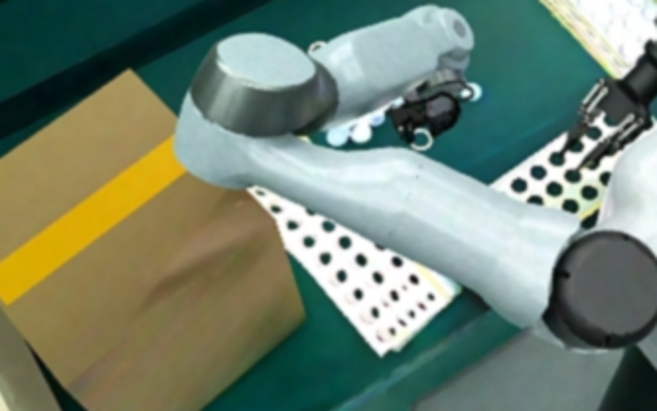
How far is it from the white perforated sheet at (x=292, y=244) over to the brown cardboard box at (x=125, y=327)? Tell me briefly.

That's roughly 1.3 feet.

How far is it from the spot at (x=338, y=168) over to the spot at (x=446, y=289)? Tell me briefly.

That's roughly 1.8 feet.

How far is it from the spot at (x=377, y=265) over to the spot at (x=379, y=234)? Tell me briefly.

That's roughly 1.8 feet.

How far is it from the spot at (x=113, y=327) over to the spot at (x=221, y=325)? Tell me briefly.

That's roughly 0.5 feet.

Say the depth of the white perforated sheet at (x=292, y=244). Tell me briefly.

About 4.7 feet from the camera.

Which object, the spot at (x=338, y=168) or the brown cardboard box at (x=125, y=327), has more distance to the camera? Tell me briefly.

I'd go with the brown cardboard box at (x=125, y=327).

